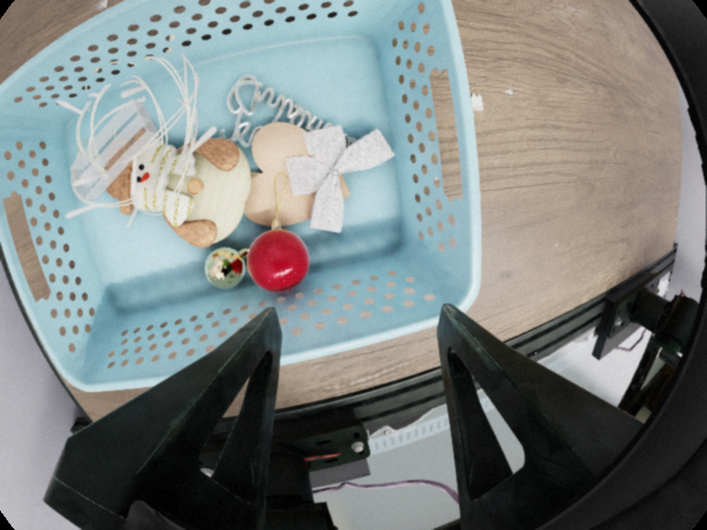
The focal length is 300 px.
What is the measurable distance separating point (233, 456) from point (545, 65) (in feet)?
1.24

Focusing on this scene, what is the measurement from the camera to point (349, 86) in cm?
19.0

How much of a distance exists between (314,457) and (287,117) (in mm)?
313

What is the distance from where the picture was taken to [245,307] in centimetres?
23.3

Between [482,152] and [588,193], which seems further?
[588,193]

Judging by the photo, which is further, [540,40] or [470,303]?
[540,40]

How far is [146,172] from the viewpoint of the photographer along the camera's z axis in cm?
16.5

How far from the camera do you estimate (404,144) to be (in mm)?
194

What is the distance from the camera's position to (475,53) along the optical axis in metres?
0.20

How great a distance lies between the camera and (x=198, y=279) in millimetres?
214

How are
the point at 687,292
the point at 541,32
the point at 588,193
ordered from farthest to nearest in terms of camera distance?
1. the point at 687,292
2. the point at 588,193
3. the point at 541,32

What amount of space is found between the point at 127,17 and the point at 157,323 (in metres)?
0.21

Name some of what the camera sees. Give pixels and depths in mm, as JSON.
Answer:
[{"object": "white lettering ornament", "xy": [237, 131], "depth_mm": 180}, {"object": "white bow ornament", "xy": [372, 155], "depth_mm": 190}, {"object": "small gold ball ornament", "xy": [222, 263], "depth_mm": 189}, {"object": "clear rectangular box", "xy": [104, 159], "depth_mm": 141}, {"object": "red ball ornament", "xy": [288, 258], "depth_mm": 183}]

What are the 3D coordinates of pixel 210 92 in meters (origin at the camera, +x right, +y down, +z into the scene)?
(-0.102, -0.123, 0.170)

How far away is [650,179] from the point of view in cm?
30.3

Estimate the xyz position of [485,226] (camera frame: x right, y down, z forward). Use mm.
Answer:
(123, -36, 256)

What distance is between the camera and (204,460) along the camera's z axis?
0.24 meters

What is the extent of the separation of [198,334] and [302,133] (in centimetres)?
15.3
